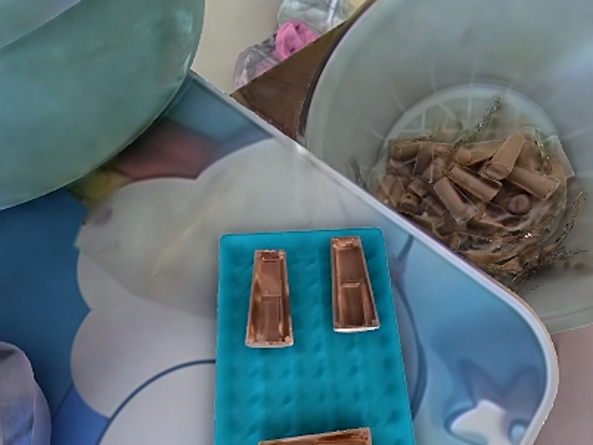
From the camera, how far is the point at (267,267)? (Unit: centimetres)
The point at (267,267) sits about 16.4 cm away.
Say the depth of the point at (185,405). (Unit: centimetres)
14.4 cm from the camera.
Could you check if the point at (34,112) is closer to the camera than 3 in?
No
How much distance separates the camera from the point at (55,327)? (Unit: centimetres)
It's about 16.0 cm away.
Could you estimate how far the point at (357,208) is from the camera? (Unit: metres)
The point at (357,208) sits about 0.191 m away.
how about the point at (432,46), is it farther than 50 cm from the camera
No
